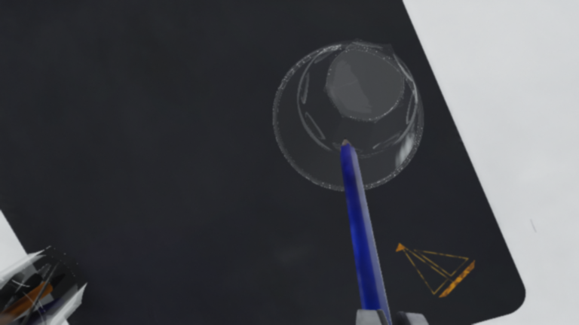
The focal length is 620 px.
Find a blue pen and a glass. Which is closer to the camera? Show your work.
Blue pen: pixel (367, 274), depth ≈ 19.4 cm
Glass: pixel (314, 101), depth ≈ 39.2 cm
Compare the depths: 19.4 < 39.2
Answer: blue pen
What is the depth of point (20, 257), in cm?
53.8
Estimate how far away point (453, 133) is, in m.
0.428
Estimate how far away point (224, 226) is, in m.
0.482
